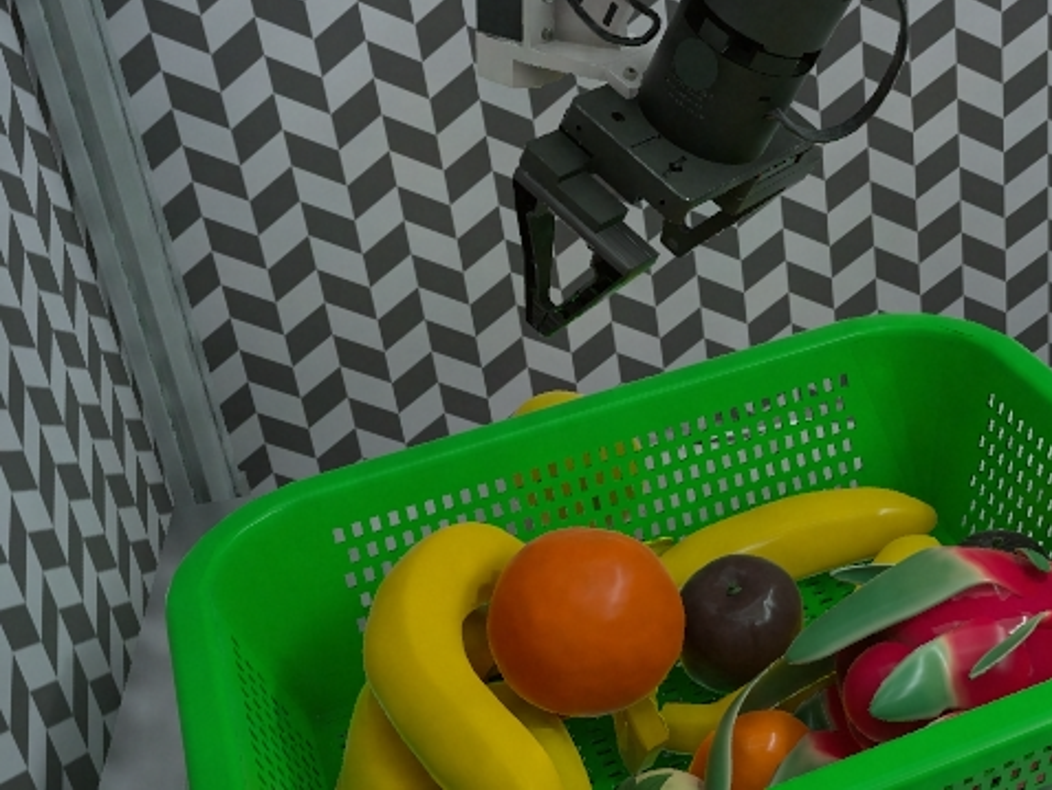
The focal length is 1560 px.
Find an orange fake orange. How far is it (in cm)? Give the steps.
Pixel: (601, 610)
Edges: (486, 621), (684, 621)
Span in the image = 684 - 486 = 198 px
Physical span: about 7.4 cm
Depth = focal length * physical span / span in the image = 1560 * 7.4 / 198 = 58.3 cm
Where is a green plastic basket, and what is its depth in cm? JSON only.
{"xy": [234, 659], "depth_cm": 57.9}
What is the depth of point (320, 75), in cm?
78.2
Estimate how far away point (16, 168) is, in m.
0.695
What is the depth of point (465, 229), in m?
0.832
